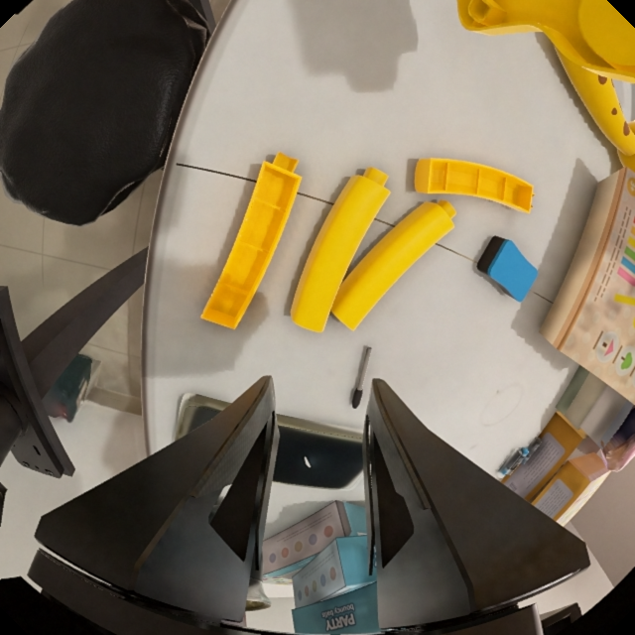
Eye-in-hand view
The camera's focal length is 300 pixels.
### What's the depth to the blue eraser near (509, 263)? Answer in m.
About 0.173 m from the camera.

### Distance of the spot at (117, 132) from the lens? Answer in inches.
I'd estimate 9.8 in.

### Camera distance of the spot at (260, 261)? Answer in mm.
Looks like 158 mm.

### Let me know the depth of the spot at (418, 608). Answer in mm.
Roughly 32 mm.

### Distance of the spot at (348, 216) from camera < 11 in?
yes

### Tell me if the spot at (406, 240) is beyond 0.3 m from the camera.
no

